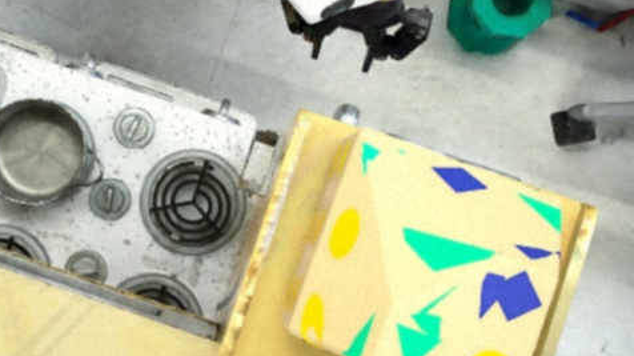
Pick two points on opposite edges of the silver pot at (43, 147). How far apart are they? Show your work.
True size ~ 13.7 cm
Opposite edges: (8, 104), (55, 199)
Apparent size = sqrt((55 - 8)**2 + (199 - 104)**2) = 106 px
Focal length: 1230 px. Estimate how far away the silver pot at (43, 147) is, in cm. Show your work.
Depth = focal length * true size / apparent size = 1230 * 13.7 / 106 = 159.0 cm
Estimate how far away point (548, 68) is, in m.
2.139
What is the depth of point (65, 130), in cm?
155.2
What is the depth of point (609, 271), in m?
2.106
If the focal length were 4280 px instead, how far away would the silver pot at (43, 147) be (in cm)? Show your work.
Depth = focal length * true size / apparent size = 4280 * 13.7 / 106 = 553.2 cm
